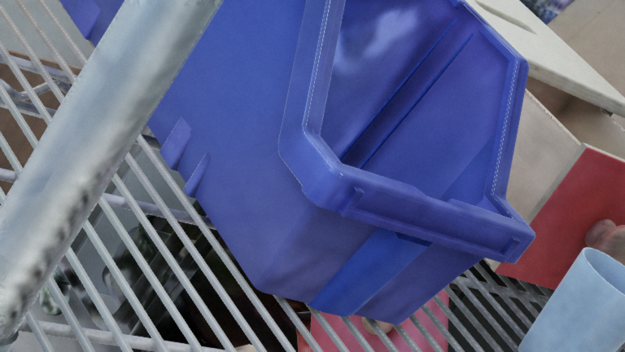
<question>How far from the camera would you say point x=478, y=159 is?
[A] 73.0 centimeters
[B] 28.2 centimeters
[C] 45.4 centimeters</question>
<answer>A</answer>
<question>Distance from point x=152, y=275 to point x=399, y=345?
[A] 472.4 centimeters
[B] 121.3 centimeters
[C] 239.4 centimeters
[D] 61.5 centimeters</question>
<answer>D</answer>
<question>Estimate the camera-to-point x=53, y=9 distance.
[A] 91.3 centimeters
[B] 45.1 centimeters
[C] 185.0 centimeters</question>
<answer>C</answer>
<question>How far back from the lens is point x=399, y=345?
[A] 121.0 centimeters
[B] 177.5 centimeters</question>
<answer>A</answer>
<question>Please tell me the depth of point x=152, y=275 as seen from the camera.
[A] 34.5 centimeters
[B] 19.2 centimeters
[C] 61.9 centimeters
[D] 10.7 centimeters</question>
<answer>C</answer>
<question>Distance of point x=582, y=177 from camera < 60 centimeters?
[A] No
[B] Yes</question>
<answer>A</answer>
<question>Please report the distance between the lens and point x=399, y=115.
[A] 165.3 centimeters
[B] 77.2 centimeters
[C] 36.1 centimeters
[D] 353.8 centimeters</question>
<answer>B</answer>
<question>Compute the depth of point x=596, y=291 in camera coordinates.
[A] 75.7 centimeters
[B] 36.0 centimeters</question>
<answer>A</answer>
